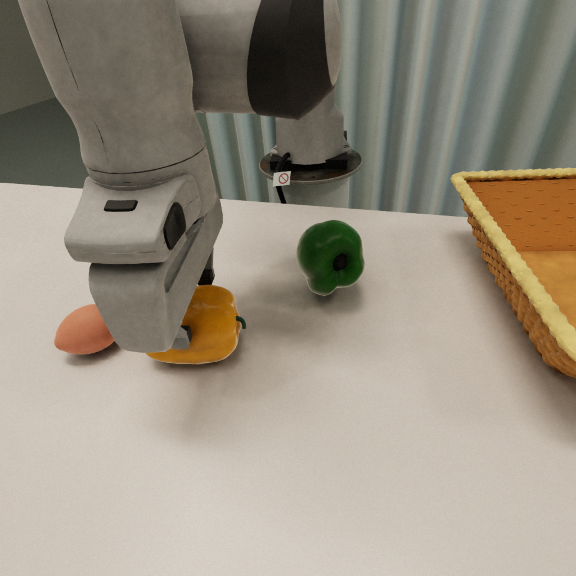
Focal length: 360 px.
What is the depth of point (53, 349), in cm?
42.1
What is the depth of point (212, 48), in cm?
25.3
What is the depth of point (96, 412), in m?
0.35
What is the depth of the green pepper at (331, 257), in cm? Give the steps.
Actual size ≈ 8.0 cm
Edges: (318, 223), (343, 287)
Apparent size = √((343 - 318)² + (287 - 223)²) = 69 px
Depth = focal length × actual size / apparent size = 360 × 8.0 / 69 = 41.7 cm
